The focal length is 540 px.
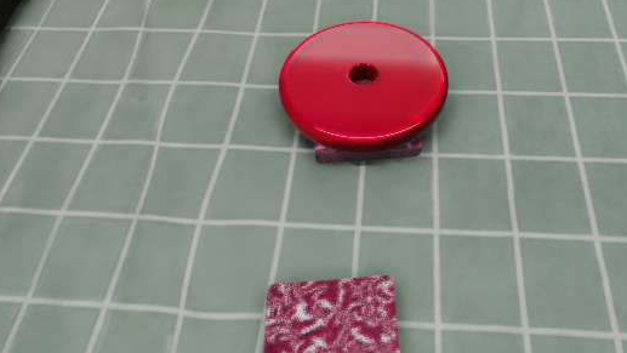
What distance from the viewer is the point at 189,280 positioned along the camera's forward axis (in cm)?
26.4

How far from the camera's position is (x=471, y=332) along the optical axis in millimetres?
238

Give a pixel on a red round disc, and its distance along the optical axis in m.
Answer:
(321, 67), 0.309 m

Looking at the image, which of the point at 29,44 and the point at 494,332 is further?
the point at 29,44

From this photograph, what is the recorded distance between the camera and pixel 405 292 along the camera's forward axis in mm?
252

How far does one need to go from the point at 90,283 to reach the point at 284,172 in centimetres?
10.9

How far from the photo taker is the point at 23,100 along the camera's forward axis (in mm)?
345

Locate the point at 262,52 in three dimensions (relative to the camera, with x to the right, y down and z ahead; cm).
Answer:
(-3.3, -8.0, 35.3)

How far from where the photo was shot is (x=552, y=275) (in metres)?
0.248

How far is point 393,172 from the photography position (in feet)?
0.952

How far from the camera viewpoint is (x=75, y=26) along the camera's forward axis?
0.384 meters

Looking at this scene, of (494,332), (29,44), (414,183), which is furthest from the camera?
(29,44)

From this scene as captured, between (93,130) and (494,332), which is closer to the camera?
(494,332)

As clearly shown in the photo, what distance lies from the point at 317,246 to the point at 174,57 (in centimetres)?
16.7

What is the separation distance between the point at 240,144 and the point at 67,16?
7.11 inches

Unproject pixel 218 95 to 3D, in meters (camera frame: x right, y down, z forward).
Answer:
(-0.057, -0.049, 0.332)

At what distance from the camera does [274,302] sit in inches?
9.81

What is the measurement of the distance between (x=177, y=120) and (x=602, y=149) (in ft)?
0.785
